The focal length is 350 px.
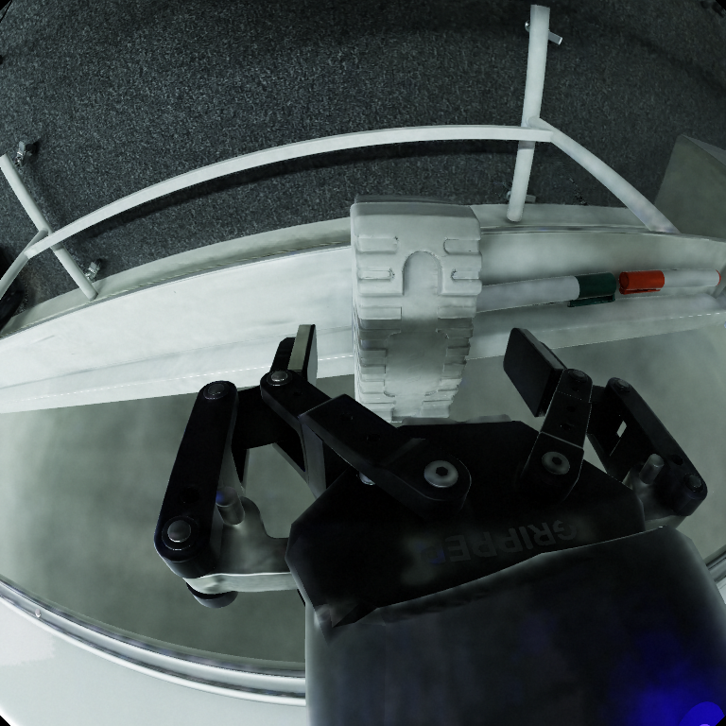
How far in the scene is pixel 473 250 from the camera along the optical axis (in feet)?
0.448

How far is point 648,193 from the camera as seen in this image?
761 mm

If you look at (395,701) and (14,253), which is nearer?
(395,701)

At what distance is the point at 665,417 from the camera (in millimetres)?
450

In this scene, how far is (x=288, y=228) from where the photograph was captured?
0.881 meters

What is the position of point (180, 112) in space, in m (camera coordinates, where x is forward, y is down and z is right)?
(0.574, -0.573, -0.418)

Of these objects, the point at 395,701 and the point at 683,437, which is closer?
the point at 395,701

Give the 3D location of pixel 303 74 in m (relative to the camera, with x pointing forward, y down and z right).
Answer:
(0.553, -0.611, -0.125)

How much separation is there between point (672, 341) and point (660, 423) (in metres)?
0.722

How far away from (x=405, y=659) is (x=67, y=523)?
30.88 inches

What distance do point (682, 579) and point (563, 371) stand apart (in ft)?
0.308

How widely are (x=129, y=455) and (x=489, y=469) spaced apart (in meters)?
0.679

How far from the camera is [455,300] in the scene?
14.6cm

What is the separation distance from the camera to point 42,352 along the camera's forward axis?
0.777 ft

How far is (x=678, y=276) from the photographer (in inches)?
7.76

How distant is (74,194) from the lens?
66.3 centimetres
